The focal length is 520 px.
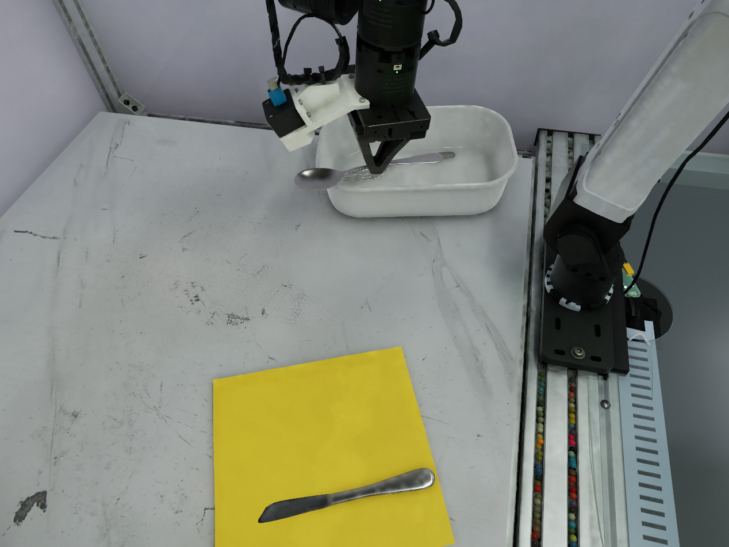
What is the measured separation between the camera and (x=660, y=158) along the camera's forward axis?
1.324ft

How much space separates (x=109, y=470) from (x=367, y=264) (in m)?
0.348

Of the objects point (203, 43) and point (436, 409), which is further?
point (203, 43)

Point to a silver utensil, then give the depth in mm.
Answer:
[315,175], 575 mm

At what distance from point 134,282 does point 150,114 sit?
42.9cm

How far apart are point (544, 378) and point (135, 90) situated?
83.0cm

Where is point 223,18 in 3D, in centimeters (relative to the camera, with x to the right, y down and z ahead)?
(-21.0, -38.2, 77.3)

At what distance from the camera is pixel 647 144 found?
1.311ft

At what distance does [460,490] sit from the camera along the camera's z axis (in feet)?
1.524

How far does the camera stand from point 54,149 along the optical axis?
83.3 centimetres

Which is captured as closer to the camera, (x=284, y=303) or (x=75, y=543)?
(x=75, y=543)

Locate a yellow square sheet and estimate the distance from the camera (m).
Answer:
[307, 445], 0.495 m

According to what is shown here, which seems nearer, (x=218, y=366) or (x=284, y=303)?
(x=218, y=366)

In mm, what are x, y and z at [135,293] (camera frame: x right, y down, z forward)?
(-277, 24, 626)

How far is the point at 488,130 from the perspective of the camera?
0.727m

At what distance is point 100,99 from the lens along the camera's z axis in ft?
3.000

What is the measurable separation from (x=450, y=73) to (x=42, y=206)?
616 mm

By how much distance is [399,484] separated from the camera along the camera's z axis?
0.464 meters

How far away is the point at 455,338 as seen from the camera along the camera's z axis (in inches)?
22.22
